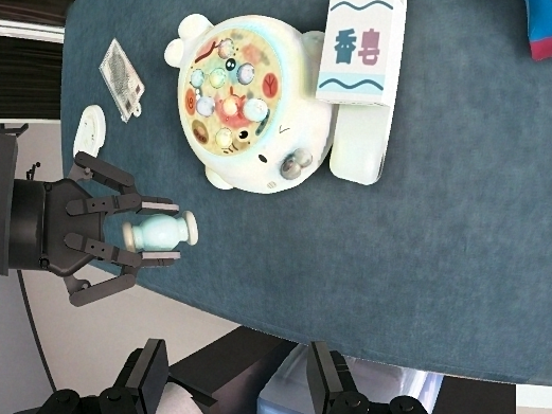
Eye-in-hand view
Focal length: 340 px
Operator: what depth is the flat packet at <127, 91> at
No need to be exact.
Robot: About 54 centimetres
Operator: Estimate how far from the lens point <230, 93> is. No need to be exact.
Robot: About 35 centimetres
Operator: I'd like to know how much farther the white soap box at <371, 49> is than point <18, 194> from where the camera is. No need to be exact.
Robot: About 5 centimetres
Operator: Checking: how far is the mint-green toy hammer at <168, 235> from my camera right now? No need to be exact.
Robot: About 29 centimetres
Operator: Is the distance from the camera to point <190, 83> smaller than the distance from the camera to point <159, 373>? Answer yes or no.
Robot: No
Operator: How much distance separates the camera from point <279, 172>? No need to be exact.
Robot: About 35 centimetres
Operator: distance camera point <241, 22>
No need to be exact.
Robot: About 33 centimetres
